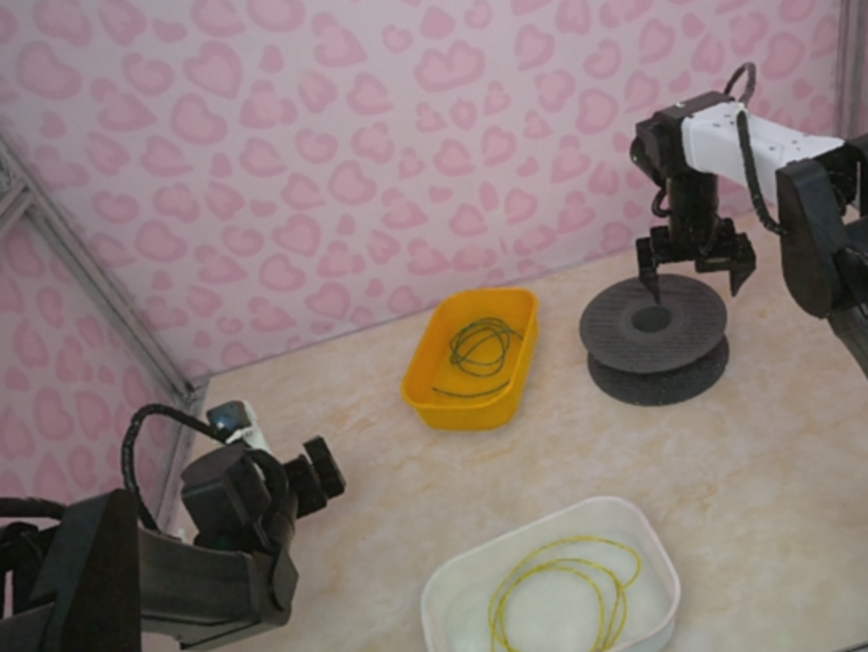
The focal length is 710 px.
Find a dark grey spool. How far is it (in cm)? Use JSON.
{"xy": [646, 364], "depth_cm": 89.5}
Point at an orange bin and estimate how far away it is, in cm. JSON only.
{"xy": [428, 353], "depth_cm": 103.7}
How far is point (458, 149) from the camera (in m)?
1.082
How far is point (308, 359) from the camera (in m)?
1.167
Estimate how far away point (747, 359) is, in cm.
95.6
